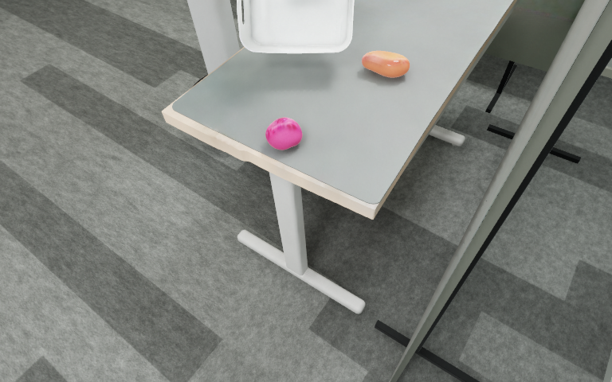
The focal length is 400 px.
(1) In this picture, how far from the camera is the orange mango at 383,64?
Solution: around 3.4 feet
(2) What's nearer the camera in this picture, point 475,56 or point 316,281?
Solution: point 475,56
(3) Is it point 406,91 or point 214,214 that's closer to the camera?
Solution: point 406,91
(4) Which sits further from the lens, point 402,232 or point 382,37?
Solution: point 402,232
